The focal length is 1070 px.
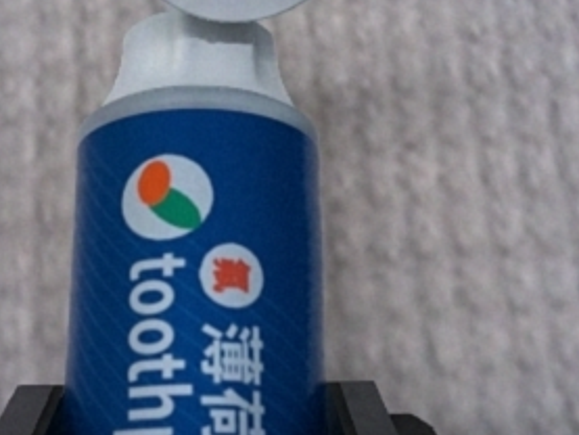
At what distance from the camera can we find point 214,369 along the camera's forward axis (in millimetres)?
135

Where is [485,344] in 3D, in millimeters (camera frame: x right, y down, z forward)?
(36, 23, 199)

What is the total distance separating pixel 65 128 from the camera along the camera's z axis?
20.9 centimetres

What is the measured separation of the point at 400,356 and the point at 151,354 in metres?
0.073

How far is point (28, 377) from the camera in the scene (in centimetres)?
19.3

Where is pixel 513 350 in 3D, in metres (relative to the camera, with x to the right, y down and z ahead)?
(0.041, 0.025, 0.199)

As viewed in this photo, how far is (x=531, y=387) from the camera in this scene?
197 millimetres

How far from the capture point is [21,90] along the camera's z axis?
0.211m

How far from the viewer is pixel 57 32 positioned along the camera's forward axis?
216mm

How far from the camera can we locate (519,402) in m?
0.196

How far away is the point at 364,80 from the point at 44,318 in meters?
0.078

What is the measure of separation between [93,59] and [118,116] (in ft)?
0.227

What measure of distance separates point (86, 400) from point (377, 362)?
7.2 cm

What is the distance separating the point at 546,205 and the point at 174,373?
0.330ft

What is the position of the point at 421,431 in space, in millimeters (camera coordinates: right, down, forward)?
(18, 29, 145)

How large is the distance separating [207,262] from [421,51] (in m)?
0.096

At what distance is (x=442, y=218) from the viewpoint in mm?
207

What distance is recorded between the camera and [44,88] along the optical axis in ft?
0.695
